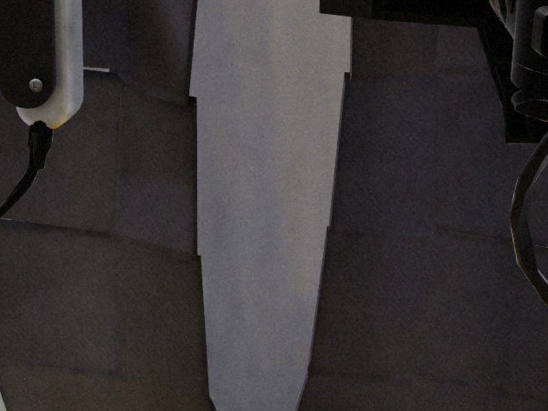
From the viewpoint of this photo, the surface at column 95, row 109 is 31.4 inches away.
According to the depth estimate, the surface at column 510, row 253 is 30.3 inches from the camera.
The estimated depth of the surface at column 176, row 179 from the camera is 31.0 inches.
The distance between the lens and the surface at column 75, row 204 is 32.1 inches.
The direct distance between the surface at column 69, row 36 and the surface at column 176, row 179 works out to 6.2 inches.
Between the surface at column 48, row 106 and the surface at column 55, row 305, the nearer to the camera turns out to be the surface at column 48, row 106.
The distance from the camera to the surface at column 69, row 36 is 25.5 inches.
